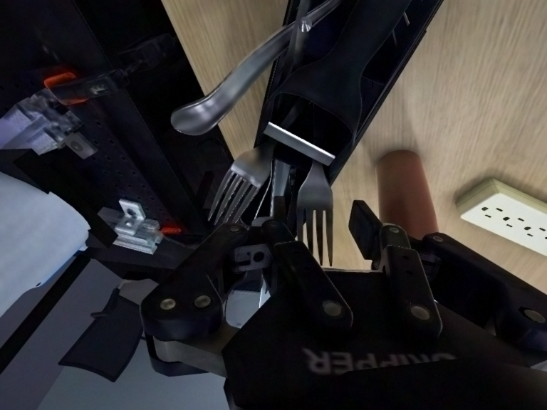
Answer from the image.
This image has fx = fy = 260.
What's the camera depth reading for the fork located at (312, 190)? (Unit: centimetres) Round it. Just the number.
18
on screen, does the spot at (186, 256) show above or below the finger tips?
below
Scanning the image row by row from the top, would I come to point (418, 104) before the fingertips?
yes
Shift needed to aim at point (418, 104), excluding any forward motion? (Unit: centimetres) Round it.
11 right; 6 up
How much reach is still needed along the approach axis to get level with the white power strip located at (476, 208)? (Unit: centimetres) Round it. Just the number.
10
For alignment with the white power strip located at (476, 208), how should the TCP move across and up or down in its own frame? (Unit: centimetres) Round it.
19 right; 5 down
